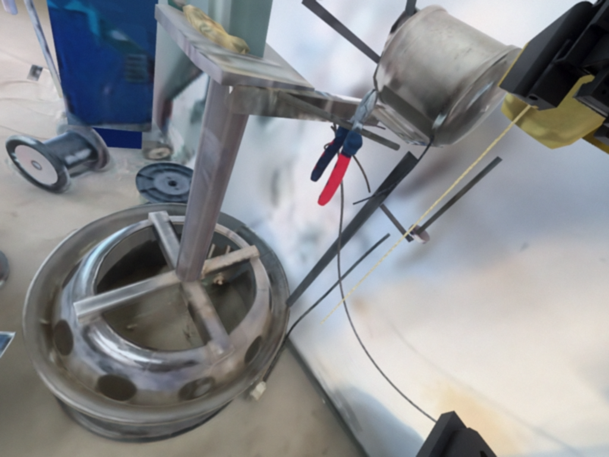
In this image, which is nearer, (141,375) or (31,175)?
(141,375)

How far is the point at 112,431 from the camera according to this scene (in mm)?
693

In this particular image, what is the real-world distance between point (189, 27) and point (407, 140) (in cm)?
30.9

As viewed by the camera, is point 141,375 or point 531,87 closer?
point 531,87

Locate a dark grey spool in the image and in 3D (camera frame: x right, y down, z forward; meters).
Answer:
(38,161), at (-0.978, -0.246, 0.968)

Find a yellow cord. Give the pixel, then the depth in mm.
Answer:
(401, 239), 314 mm

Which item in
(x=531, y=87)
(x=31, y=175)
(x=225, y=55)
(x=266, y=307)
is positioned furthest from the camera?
(x=31, y=175)

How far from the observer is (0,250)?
84.3cm

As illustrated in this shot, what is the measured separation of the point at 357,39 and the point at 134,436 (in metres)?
1.036

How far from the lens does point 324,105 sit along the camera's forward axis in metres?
0.378

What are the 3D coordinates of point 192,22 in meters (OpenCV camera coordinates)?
(-0.136, -0.248, 0.318)

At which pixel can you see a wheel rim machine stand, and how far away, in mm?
(85, 380), 557 mm

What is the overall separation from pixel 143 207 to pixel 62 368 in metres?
0.468

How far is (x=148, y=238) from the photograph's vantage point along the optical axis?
3.012 feet

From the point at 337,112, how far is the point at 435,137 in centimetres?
14.9

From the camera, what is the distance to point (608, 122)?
159 millimetres

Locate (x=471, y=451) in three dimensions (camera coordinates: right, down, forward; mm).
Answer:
(100, 133, 158)

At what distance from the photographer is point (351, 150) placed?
35.2 centimetres

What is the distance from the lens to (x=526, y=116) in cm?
22.6

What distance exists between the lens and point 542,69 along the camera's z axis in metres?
0.180
